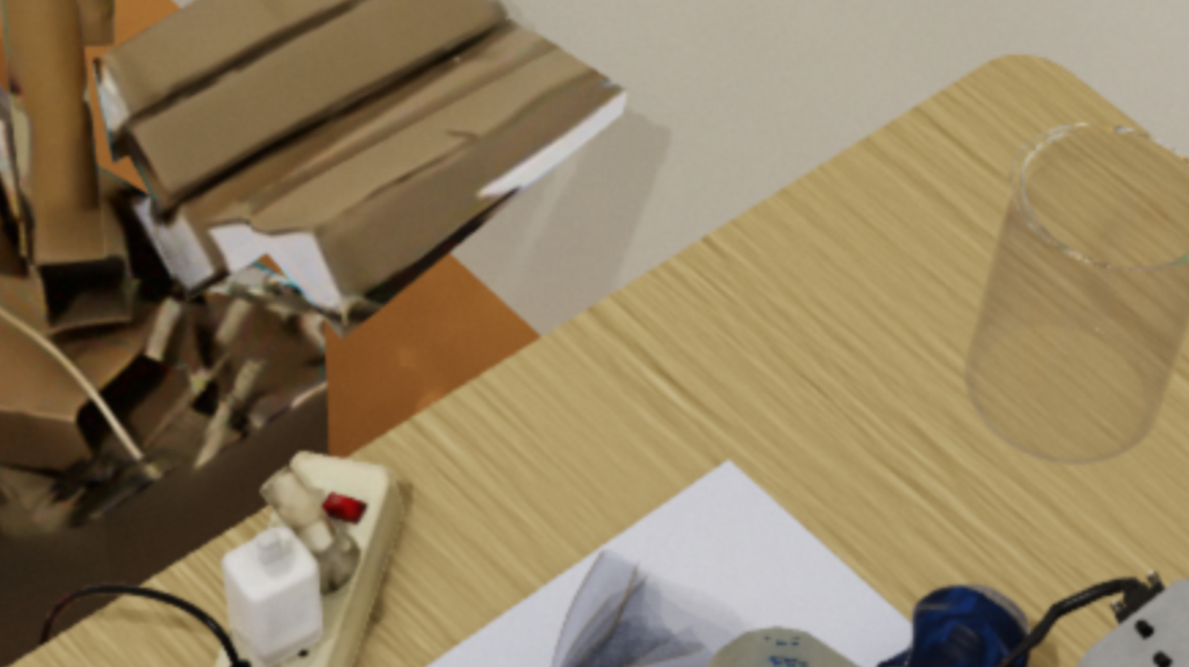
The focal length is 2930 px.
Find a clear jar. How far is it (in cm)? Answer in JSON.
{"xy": [1097, 250], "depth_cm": 150.7}
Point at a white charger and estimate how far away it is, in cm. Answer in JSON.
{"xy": [266, 621], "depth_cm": 127.0}
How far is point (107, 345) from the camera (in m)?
2.004
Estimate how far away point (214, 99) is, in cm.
200.3
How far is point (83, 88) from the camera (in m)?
2.008
